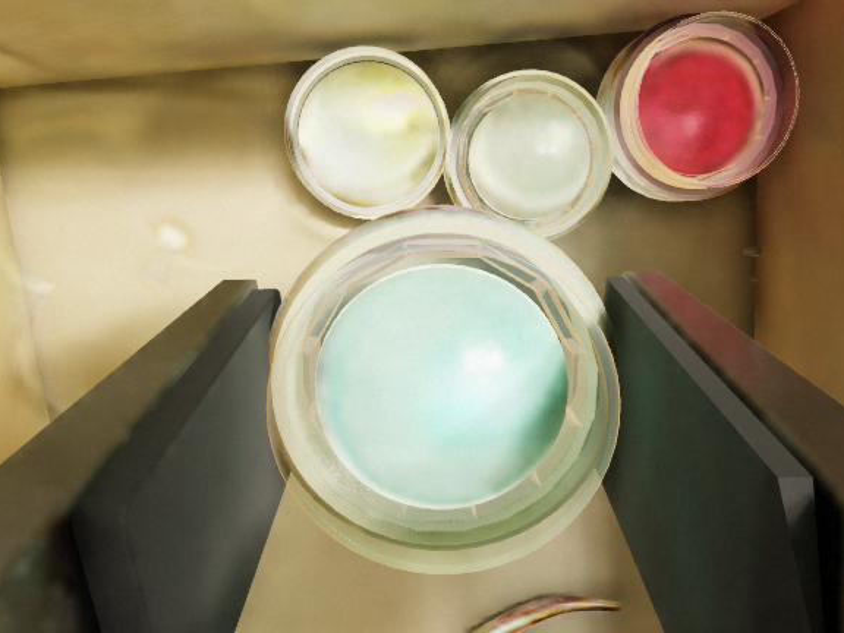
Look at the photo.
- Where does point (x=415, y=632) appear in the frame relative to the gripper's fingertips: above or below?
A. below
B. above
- A.
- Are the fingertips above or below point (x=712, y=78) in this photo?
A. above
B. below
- B.
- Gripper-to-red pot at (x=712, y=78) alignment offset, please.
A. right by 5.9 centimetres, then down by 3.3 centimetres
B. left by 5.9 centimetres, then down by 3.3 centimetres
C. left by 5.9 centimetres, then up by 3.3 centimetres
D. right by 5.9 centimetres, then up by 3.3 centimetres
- D.
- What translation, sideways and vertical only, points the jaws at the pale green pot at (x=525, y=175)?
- right by 2.0 centimetres, then up by 1.3 centimetres
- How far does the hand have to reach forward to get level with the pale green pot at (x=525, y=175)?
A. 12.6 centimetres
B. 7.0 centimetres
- B.
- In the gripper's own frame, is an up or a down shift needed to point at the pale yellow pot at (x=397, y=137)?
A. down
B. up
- B.
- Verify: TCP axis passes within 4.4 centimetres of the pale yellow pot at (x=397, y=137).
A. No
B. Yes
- B.
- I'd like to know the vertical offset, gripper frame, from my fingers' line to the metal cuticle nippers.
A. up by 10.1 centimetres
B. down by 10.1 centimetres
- B.
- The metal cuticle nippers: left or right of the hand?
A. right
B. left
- A.
